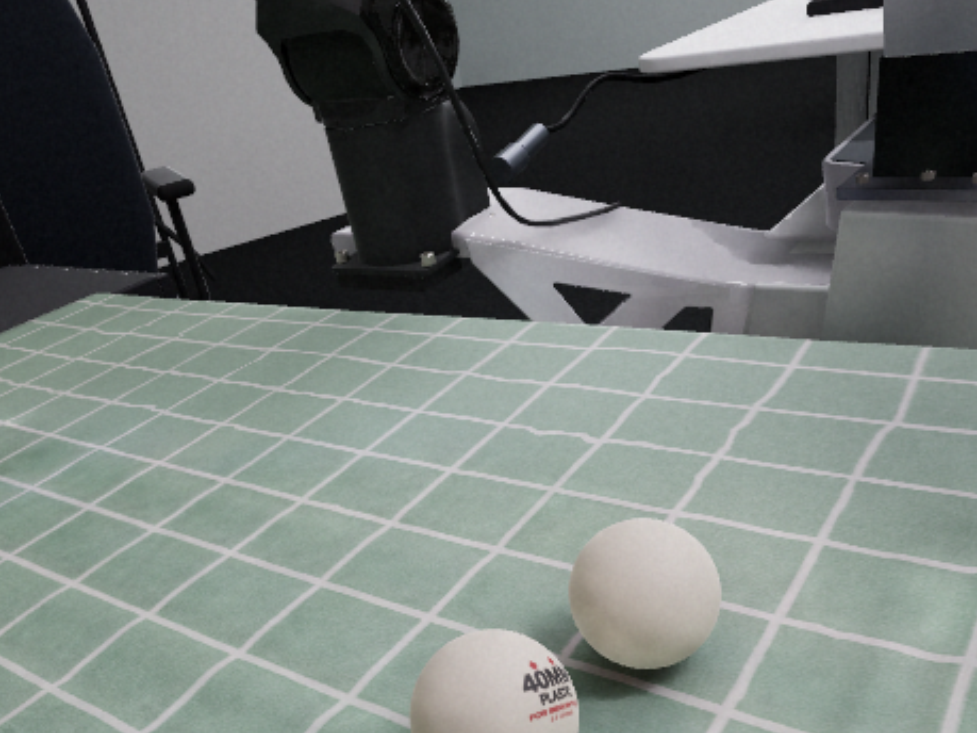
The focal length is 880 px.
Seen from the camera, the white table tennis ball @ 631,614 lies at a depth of 22 centimetres.
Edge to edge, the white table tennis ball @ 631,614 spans 4 centimetres.
